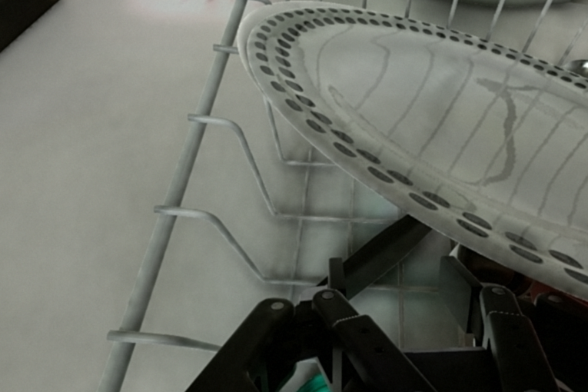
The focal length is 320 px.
Determine which is closer to the fingertips between the spot at <28, 130> and the spot at <25, 287>. Answer: The spot at <25, 287>
